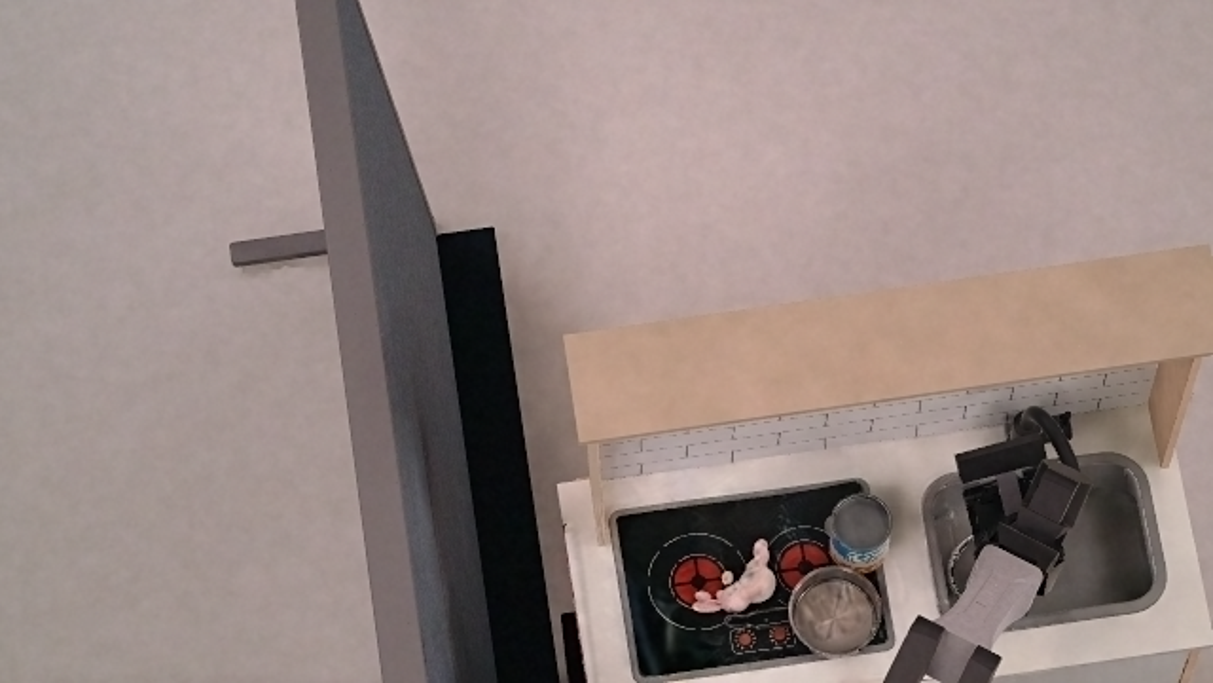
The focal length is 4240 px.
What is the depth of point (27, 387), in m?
5.313
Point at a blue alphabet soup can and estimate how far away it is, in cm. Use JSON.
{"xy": [838, 553], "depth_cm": 444.9}
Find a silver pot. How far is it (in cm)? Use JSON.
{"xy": [817, 611], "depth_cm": 446.7}
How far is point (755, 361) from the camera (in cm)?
411.6
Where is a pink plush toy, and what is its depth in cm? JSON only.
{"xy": [762, 585], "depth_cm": 445.0}
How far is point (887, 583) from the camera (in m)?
4.483
